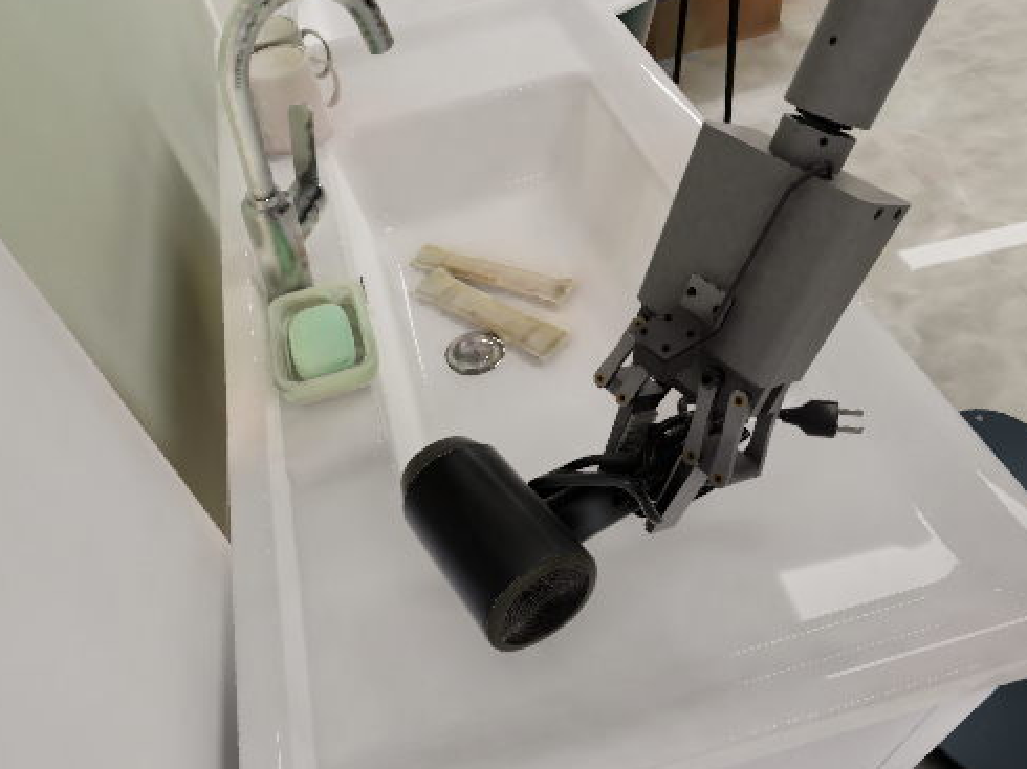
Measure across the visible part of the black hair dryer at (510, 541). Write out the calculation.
Real size: about 13.0 cm
Edge pixels: (400, 480), (594, 588)
Size in the image = sqrt((594 - 400)^2 + (588 - 480)^2) = 222 px
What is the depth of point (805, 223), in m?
0.33
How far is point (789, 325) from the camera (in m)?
0.35
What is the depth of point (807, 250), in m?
0.34
